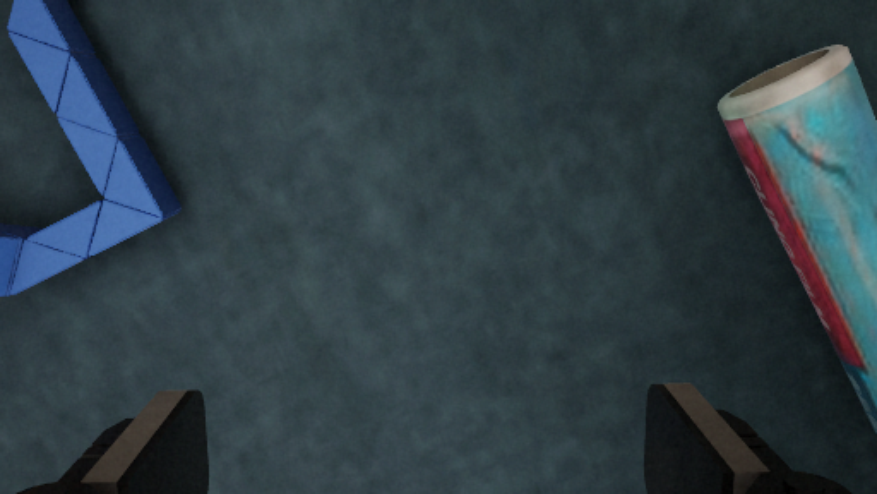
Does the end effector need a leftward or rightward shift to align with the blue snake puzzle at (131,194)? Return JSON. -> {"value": "left"}
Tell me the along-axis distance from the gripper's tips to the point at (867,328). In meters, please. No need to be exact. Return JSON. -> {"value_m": 0.14}
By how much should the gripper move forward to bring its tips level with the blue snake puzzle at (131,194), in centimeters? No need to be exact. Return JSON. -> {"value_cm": 16}
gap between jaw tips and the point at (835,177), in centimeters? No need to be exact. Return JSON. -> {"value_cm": 20}
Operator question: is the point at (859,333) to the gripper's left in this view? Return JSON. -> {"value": false}
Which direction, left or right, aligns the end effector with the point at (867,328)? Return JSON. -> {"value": "right"}
